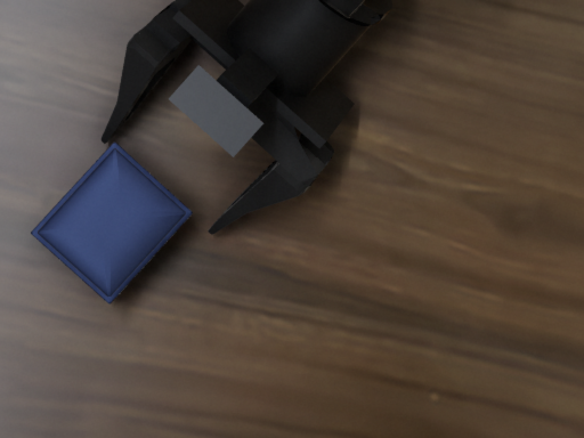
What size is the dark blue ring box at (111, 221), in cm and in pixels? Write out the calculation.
Real size ≈ 6.7 cm
Edge pixels: (69, 269), (153, 176)
Size in pixels = √((153 - 69)² + (269 - 176)²) = 125 px
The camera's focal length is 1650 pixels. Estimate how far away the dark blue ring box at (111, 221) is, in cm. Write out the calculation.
Depth = focal length · real size / size in pixels = 1650 · 6.7 / 125 = 88.4 cm
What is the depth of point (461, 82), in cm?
95.5
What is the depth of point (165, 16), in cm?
89.1
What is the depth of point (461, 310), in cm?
95.2
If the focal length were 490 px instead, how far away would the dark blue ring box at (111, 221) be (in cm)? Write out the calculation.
Depth = focal length · real size / size in pixels = 490 · 6.7 / 125 = 26.3 cm
